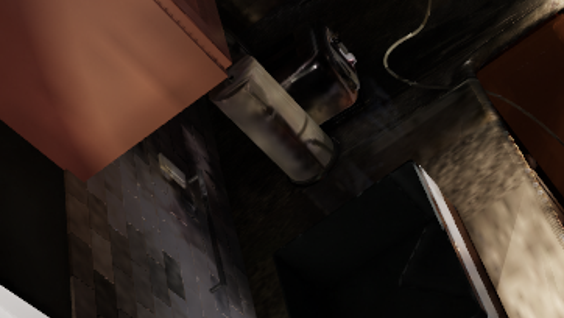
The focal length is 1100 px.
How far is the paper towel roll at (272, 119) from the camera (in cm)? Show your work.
Physical size ≈ 11.9 cm
Edges: (252, 140), (293, 99)
Size in the image = √((293 - 252)² + (140 - 99)²) = 58 px
Distance = focal length · physical size / size in the image = 1100 · 11.9 / 58 = 225.7 cm
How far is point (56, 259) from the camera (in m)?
1.632
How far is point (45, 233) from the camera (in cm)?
165.1
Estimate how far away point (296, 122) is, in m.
2.241
